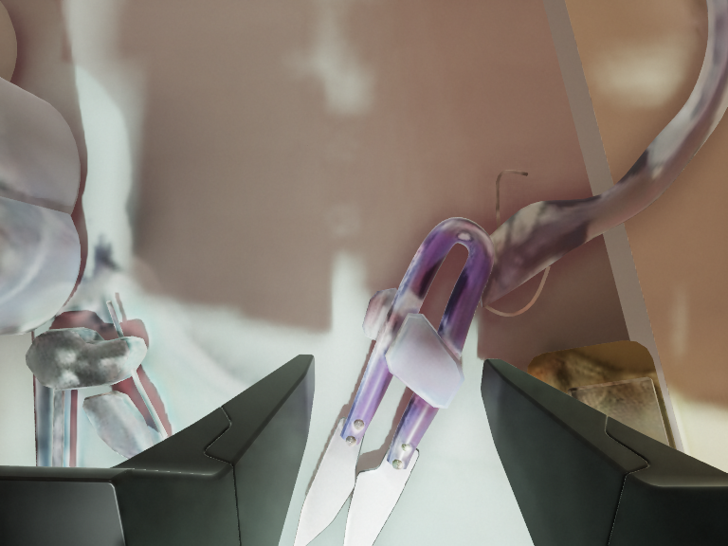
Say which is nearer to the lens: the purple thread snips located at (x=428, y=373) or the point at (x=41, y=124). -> the purple thread snips located at (x=428, y=373)
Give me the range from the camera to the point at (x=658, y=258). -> about 4.4 inches
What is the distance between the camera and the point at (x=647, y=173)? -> about 4.2 inches
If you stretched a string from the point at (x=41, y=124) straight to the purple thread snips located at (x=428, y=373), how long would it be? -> about 5.9 inches
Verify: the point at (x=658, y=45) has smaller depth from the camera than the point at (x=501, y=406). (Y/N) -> N
